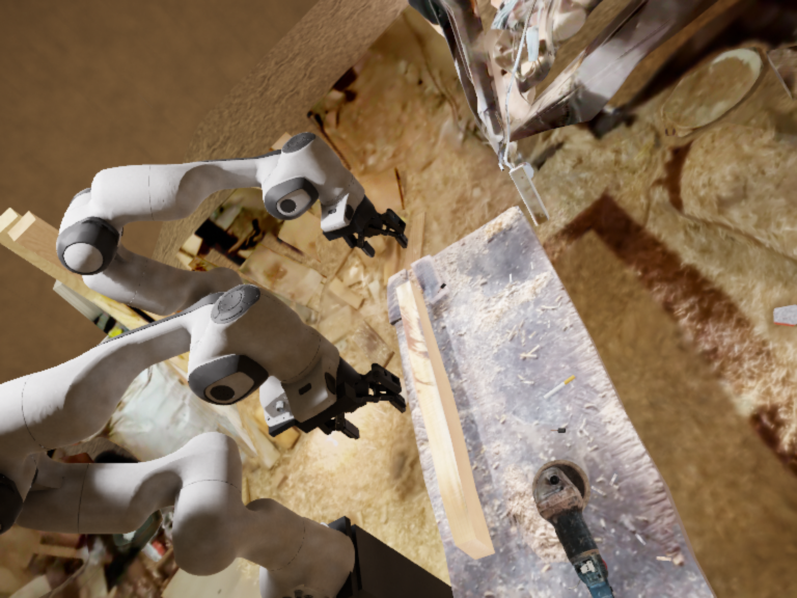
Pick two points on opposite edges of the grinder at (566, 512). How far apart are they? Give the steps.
Real size: about 21.0 cm
Edge pixels: (554, 459), (581, 580)
Apparent size = sqrt((581 - 554)^2 + (580 - 459)^2) = 124 px
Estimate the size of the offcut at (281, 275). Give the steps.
Real size: about 31.3 cm
Edge pixels: (246, 258), (320, 294)
Apparent size = sqrt((320 - 246)^2 + (294 - 258)^2) = 82 px
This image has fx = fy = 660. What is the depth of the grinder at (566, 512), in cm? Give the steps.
Depth = focal length * real size / apparent size = 660 * 21.0 / 124 = 111.8 cm
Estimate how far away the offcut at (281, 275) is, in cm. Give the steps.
Depth = focal length * real size / apparent size = 660 * 31.3 / 82 = 251.9 cm
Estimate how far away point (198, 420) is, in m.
2.344
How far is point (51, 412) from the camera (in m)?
0.876
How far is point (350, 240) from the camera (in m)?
1.480
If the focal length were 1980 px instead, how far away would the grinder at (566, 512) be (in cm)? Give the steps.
Depth = focal length * real size / apparent size = 1980 * 21.0 / 124 = 335.3 cm
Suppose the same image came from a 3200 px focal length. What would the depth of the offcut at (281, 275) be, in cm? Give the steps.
Depth = focal length * real size / apparent size = 3200 * 31.3 / 82 = 1221.5 cm
